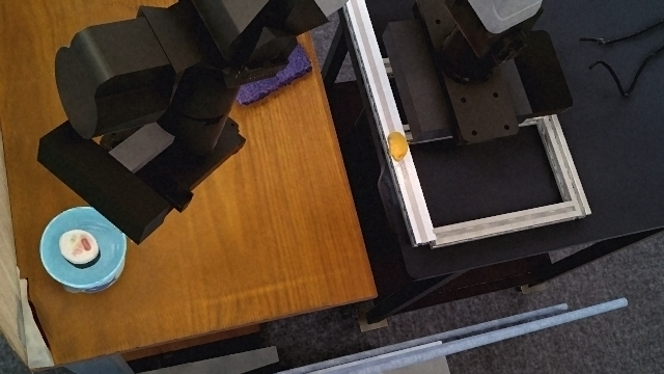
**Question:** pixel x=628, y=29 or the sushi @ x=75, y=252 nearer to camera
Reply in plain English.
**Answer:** I'd say the sushi @ x=75, y=252.

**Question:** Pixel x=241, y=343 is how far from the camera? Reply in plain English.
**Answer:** 55.0 inches from the camera.

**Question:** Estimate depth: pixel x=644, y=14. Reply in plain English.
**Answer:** The depth is 39.6 inches.

